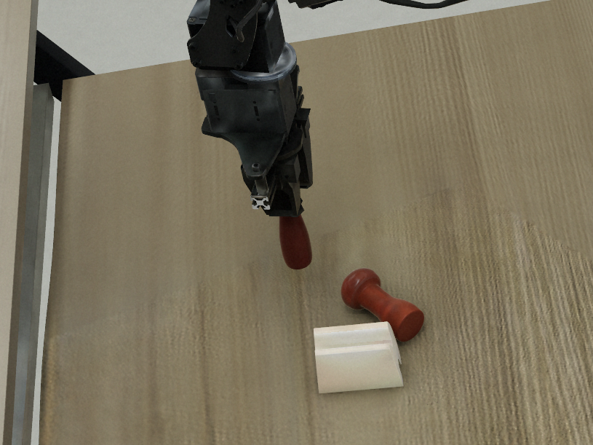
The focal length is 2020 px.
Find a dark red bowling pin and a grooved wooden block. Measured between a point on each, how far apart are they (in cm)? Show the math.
Dark red bowling pin: pixel (295, 228), depth ≈ 123.5 cm
Grooved wooden block: pixel (371, 366), depth ≈ 122.7 cm
Gap in the image plane ≈ 9.5 cm
Depth gap = 123.5 − 122.7 = 0.8 cm
Straight-line distance = √(gap in the image plane² + depth gap²) = √(9.5² + 0.8²) = 9.5 cm
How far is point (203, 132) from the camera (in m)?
1.188
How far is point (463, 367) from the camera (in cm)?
124.1
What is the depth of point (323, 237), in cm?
135.0
